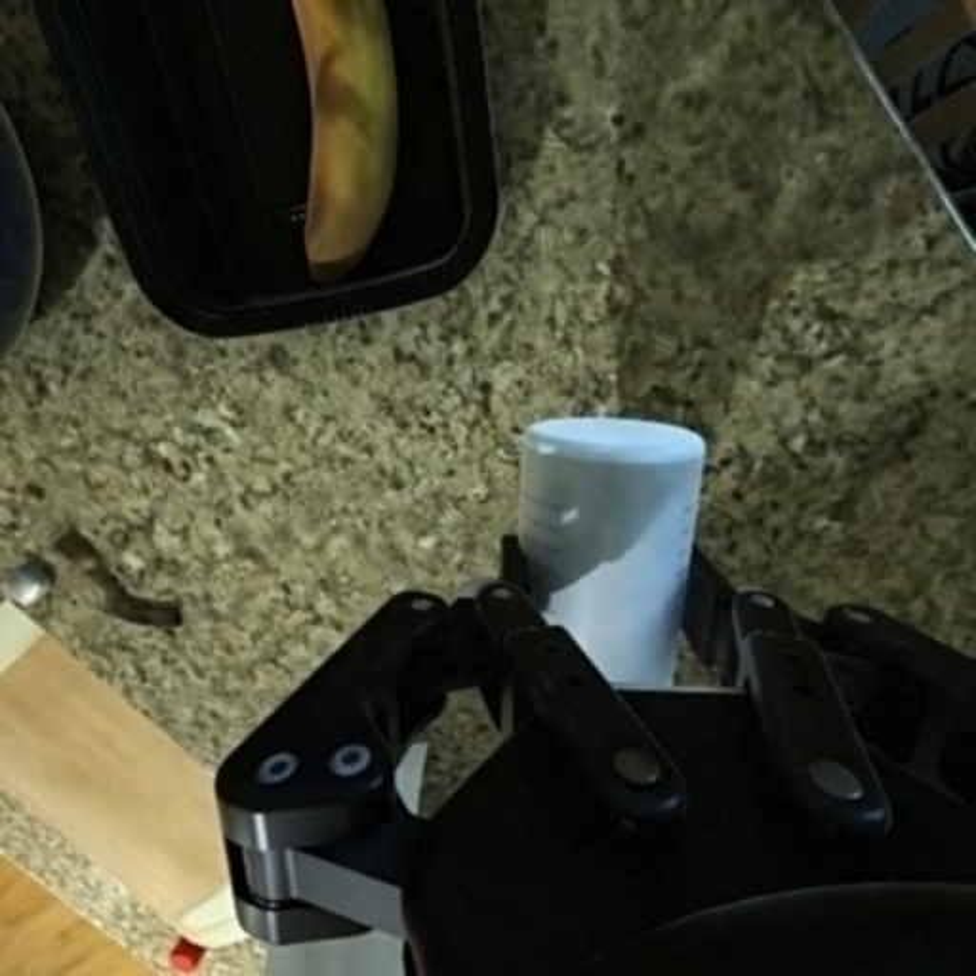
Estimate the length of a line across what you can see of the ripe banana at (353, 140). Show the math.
Actual size ≈ 3.2 cm
Edge pixels: (312, 142), (397, 138)
Size in pixels = √((397 - 312)² + (142 - 138)²) = 85 px
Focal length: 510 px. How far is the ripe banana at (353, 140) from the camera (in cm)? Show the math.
Depth = focal length · actual size / size in pixels = 510 · 3.2 / 85 = 19.2 cm
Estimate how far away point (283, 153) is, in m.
0.214
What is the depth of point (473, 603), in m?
0.125
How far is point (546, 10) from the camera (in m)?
0.194
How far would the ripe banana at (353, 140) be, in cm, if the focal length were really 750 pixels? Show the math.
Depth = focal length · actual size / size in pixels = 750 · 3.2 / 85 = 28.2 cm
